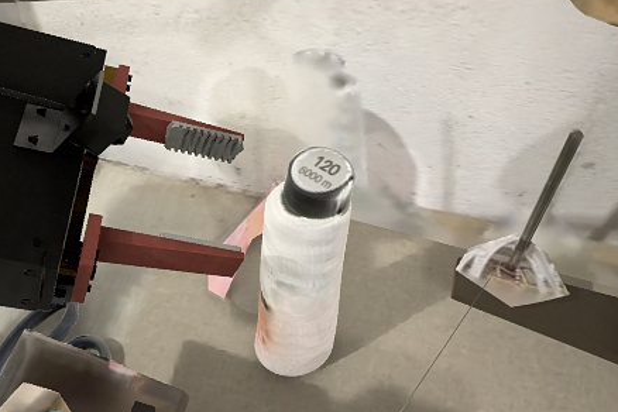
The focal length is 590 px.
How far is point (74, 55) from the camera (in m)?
0.31
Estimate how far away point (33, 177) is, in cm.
26.1
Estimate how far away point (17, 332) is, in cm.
45.0
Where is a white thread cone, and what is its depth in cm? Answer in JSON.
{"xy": [320, 194], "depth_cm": 29.3}
